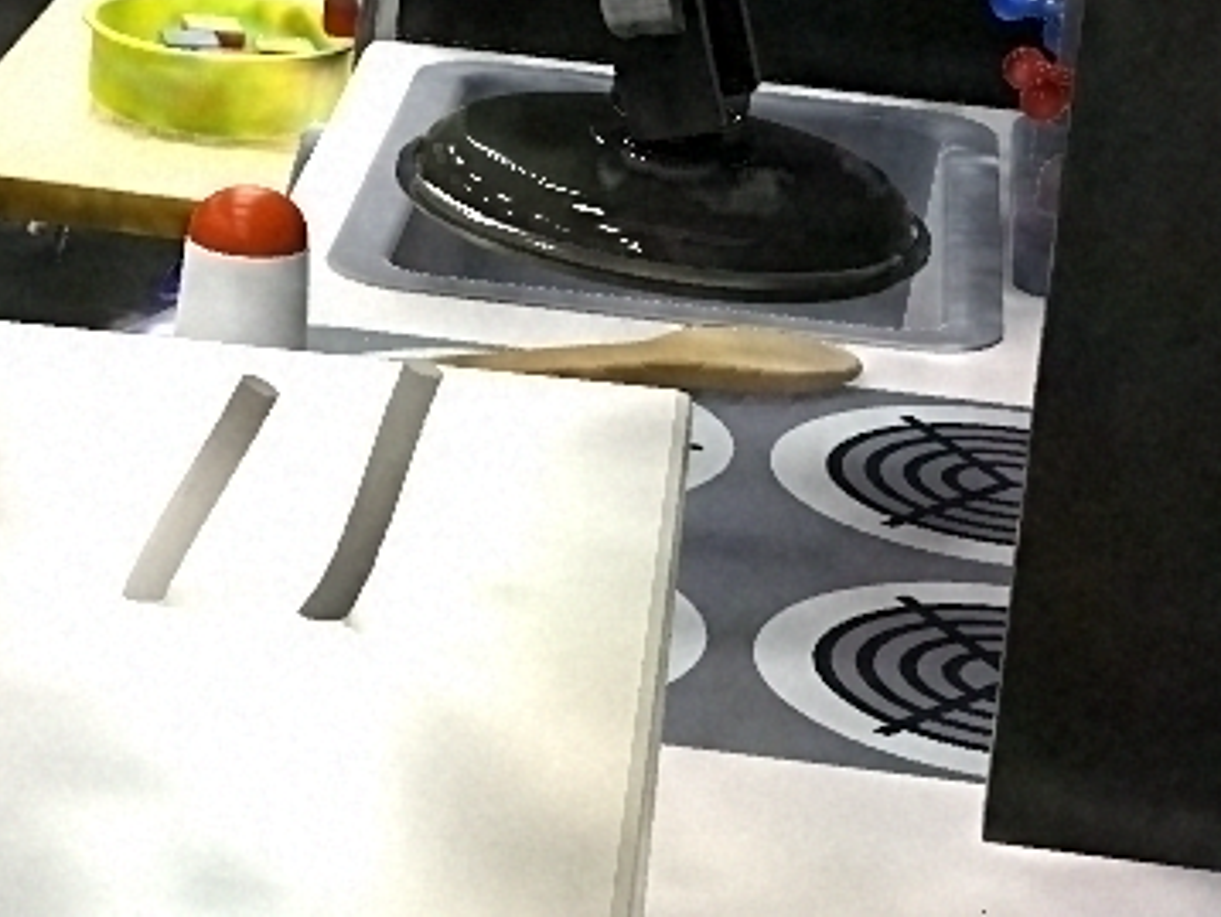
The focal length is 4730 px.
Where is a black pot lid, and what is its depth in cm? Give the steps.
Position in the image: (724, 223)
Opposite edges: (402, 189), (899, 189)
Span in the image = 899 - 402 = 497 px
True span: about 11.4 cm
Distance = focal length * true span / span in the image = 4730 * 11.4 / 497 = 108.5 cm
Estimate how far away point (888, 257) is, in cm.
105.3
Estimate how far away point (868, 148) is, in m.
1.496
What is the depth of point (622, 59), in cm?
105.5
